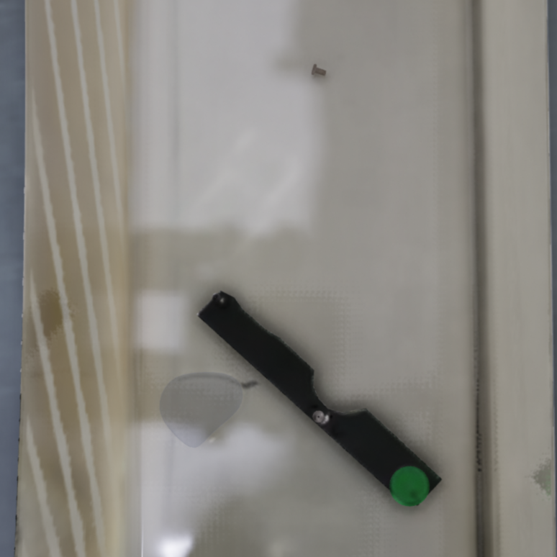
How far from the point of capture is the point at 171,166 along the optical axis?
15.9 centimetres

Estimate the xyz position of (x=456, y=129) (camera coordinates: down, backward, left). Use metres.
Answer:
(-0.033, -0.158, -0.039)

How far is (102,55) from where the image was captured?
145 mm

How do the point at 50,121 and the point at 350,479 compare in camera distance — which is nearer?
the point at 50,121

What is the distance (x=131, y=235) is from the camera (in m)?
0.16

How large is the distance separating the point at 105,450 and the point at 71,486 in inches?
0.59

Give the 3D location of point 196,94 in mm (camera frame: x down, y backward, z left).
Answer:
(-41, -159, 18)

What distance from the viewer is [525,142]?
0.12 meters

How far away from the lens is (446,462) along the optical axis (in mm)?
156

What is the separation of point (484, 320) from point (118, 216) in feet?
0.27

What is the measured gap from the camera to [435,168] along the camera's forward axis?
15.8cm

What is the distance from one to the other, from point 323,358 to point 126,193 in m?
0.06

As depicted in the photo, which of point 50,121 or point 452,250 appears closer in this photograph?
point 50,121

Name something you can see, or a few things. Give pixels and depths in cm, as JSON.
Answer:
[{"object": "black bracket", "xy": [379, 453], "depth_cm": 15.4}, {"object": "translucent plastic pick", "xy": [186, 395], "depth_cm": 15.6}]

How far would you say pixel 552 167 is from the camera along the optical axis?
161 millimetres

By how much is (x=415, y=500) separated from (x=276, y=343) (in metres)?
0.04

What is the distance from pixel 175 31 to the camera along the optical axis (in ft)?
0.52
